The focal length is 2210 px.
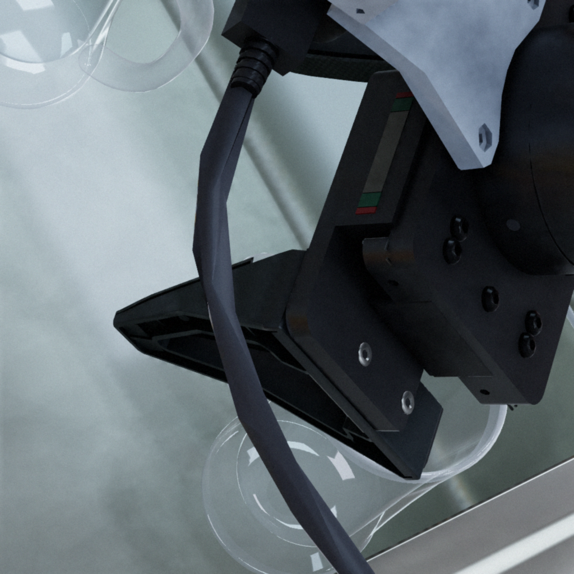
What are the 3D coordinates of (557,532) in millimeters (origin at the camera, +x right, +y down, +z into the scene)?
(74, 67, 607)

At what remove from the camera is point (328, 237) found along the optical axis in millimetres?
479

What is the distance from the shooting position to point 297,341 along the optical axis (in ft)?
1.560

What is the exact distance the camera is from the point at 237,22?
0.450 meters

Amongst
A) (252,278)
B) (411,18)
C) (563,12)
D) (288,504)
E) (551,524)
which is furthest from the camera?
(551,524)

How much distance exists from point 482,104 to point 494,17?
0.067ft

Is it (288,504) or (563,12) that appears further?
(563,12)

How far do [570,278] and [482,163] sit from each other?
0.198 feet

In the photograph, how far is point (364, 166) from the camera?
1.594 ft

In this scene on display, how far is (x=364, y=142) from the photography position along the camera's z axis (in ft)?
1.609

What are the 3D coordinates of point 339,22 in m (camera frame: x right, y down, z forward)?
(0.011, -0.054, 0.455)

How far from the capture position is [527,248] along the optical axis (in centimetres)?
49.2

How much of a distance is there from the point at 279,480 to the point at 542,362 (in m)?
0.113

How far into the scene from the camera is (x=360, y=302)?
1.597ft

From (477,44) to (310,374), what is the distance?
0.264 feet

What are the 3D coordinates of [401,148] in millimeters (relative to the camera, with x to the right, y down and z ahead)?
(25, -30, 483)

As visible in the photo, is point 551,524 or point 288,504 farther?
point 551,524

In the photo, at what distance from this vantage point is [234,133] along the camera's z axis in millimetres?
444

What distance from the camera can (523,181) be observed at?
1.579 ft

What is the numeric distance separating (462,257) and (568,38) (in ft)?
0.175

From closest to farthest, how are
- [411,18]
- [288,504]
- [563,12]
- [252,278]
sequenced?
1. [288,504]
2. [411,18]
3. [252,278]
4. [563,12]

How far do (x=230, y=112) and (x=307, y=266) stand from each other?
1.82 inches
